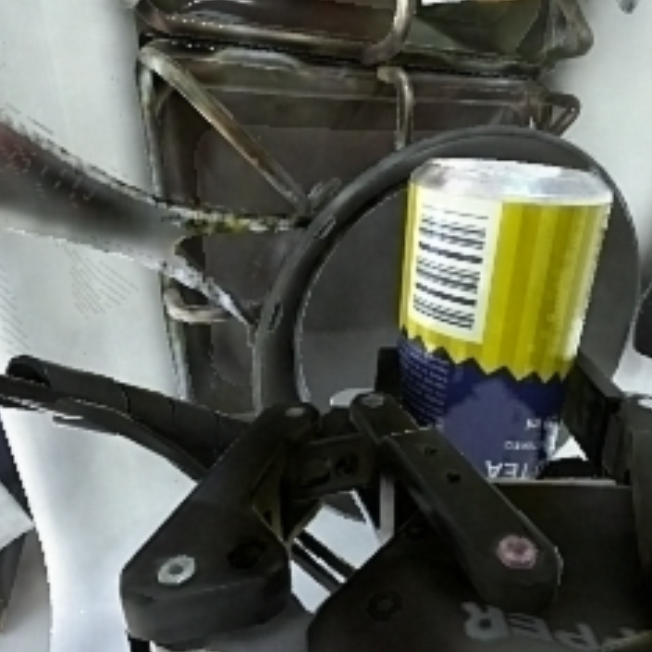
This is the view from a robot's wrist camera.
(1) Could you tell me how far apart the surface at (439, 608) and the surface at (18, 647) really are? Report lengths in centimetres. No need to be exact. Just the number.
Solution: 60
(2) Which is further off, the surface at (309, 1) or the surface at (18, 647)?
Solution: surface at (18, 647)
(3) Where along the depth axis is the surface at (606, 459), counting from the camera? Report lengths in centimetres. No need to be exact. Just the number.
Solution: 12
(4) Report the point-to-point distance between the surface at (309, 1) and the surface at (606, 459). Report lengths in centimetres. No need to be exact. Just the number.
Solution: 24
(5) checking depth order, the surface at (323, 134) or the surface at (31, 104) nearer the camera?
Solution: surface at (31, 104)
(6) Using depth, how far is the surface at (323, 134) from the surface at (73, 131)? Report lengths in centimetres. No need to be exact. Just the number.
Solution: 11
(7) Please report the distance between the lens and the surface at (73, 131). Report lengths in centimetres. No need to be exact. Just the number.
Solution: 22
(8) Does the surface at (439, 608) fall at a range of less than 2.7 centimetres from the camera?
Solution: no
